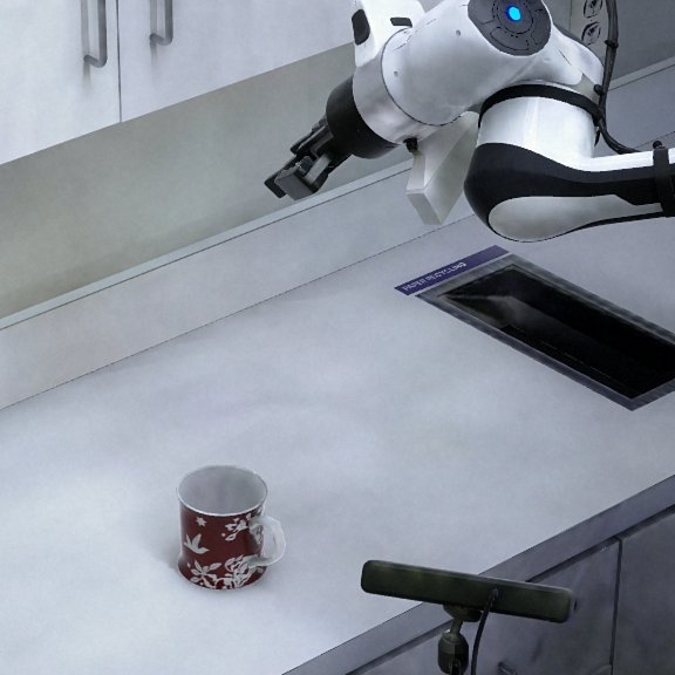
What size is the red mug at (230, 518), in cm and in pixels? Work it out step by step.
Actual size: about 12.8 cm
Endpoints: (229, 465), (232, 589)
Apparent size = sqrt((232 - 229)^2 + (589 - 465)^2) = 124 px
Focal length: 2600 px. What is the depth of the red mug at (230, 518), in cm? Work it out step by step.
Distance = focal length * actual size / apparent size = 2600 * 12.8 / 124 = 268.4 cm
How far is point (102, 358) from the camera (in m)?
3.021
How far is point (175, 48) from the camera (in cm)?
248.5
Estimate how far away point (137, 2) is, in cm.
243.4
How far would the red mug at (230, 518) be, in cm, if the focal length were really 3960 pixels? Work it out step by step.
Distance = focal length * actual size / apparent size = 3960 * 12.8 / 124 = 408.8 cm
